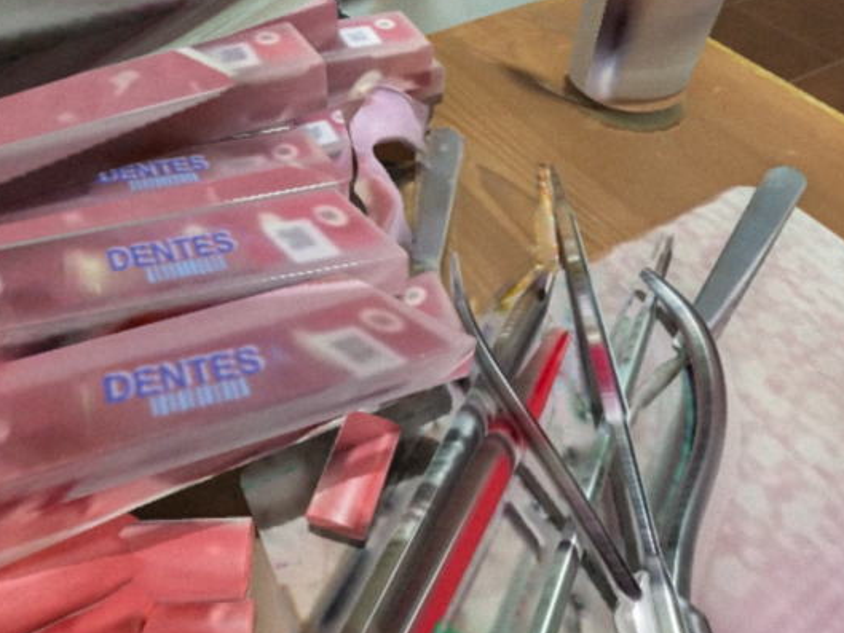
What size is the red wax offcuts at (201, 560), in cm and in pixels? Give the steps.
Physical size ≈ 2.1 cm
Edge pixels: (143, 563), (253, 559)
Size in pixels = √((253 - 143)² + (563 - 559)²) = 110 px
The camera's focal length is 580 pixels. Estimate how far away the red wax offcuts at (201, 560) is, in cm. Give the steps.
Depth = focal length · physical size / size in pixels = 580 · 2.1 / 110 = 11.1 cm
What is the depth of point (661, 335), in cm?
16.7
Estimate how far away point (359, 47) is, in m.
0.179
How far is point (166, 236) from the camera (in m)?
0.126
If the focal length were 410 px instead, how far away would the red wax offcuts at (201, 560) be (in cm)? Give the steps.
Depth = focal length · physical size / size in pixels = 410 · 2.1 / 110 = 7.8 cm
